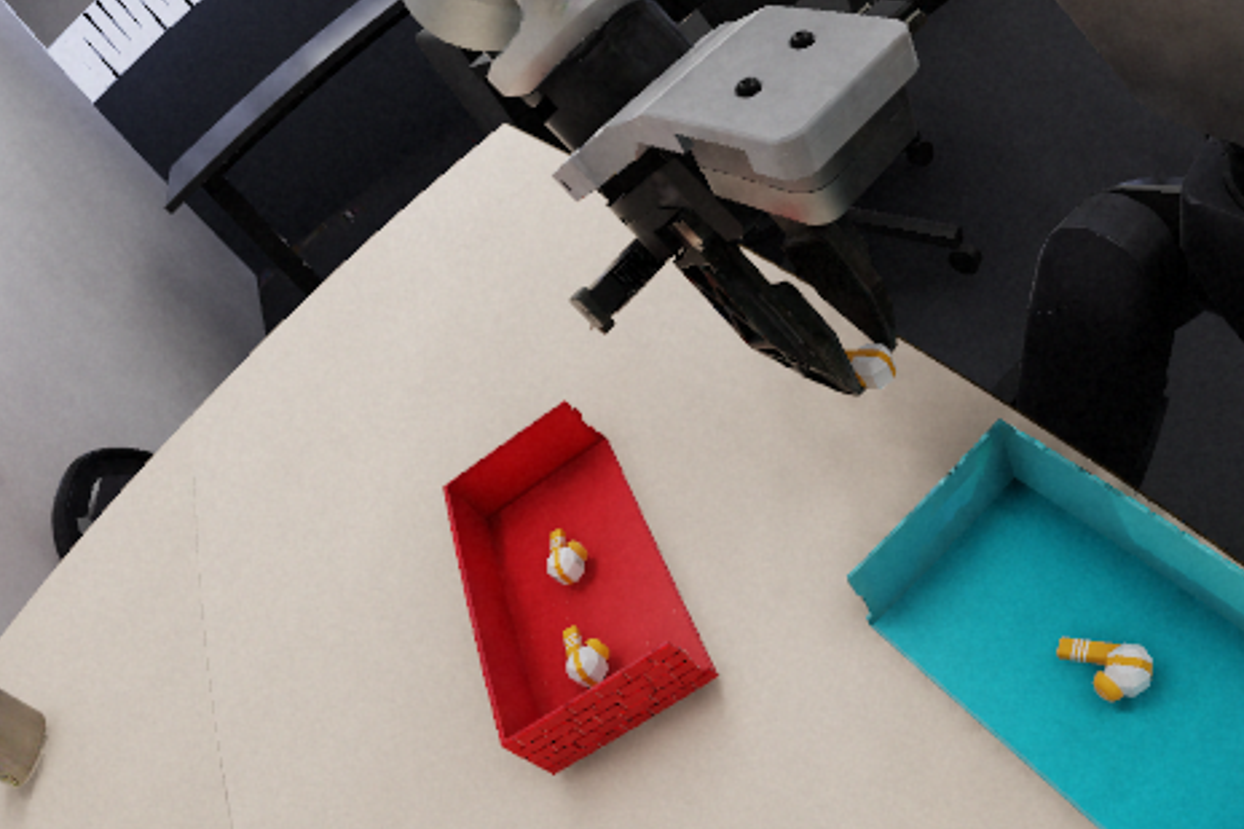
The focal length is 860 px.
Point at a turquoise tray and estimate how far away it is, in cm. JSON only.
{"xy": [1221, 653], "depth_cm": 21.7}
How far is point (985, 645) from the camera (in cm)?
25.8
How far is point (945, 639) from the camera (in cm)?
26.6
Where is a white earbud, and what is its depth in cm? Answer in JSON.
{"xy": [1138, 669], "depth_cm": 21.6}
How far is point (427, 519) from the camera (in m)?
0.437
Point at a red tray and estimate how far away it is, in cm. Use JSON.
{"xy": [513, 664], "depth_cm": 33.3}
